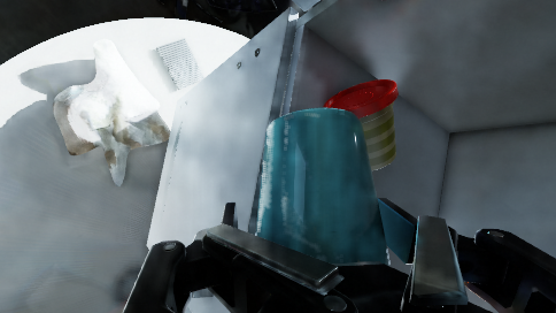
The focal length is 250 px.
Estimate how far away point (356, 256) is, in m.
0.112
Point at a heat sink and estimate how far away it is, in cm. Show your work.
Pixel: (187, 67)
Edge pixels: (166, 70), (194, 56)
Apparent size = √((194 - 166)² + (70 - 56)²) = 31 px
Actual size ≈ 6.2 cm
Depth = focal length · actual size / apparent size = 250 · 6.2 / 31 = 50.0 cm
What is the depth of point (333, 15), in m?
0.168
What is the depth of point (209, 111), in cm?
28.0
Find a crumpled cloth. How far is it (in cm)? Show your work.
Pixel: (131, 113)
Edge pixels: (69, 151), (139, 82)
Apparent size = √((139 - 69)² + (151 - 82)²) = 98 px
Actual size ≈ 16.4 cm
Depth = focal length · actual size / apparent size = 250 · 16.4 / 98 = 41.8 cm
